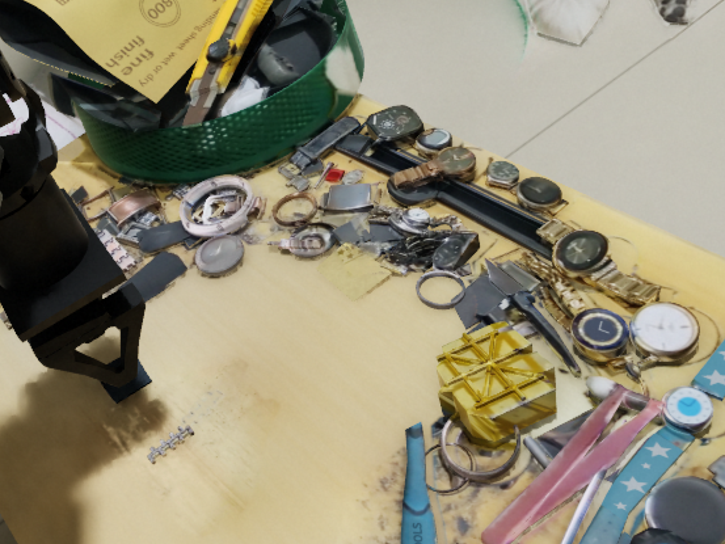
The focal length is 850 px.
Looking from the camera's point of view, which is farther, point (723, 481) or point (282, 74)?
point (282, 74)

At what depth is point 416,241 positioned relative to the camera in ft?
1.994

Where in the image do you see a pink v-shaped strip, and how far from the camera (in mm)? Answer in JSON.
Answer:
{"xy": [551, 493], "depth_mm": 467}

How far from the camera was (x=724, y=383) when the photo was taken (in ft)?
1.619

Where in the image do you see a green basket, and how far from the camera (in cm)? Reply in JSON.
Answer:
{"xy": [228, 135], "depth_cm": 69.5}

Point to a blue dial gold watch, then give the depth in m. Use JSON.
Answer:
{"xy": [605, 342], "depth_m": 0.518}

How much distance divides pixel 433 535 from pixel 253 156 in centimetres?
36.7

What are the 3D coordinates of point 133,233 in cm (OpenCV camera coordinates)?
(-18.6, -3.1, 68.8)

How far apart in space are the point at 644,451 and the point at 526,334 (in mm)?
104

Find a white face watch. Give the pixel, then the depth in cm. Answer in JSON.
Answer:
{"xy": [665, 344], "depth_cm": 51.3}

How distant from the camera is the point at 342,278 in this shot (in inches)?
24.10

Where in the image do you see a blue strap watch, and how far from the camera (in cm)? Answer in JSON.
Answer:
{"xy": [643, 476], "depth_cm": 46.5}

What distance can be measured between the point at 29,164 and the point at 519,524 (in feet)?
1.062

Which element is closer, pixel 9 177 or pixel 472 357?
pixel 9 177

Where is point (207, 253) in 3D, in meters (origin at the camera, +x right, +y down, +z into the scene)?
(-0.119, -0.014, 0.652)

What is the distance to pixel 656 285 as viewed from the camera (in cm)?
54.6

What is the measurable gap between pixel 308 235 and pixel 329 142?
0.349ft

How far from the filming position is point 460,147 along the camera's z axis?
66.9cm

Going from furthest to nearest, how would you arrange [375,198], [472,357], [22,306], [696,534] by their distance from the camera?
[375,198], [472,357], [22,306], [696,534]

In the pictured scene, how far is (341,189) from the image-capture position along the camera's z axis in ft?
2.202

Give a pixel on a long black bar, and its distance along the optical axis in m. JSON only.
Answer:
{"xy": [514, 219], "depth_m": 0.618}

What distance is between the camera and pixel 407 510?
0.475 metres

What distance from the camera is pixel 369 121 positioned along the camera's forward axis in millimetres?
716
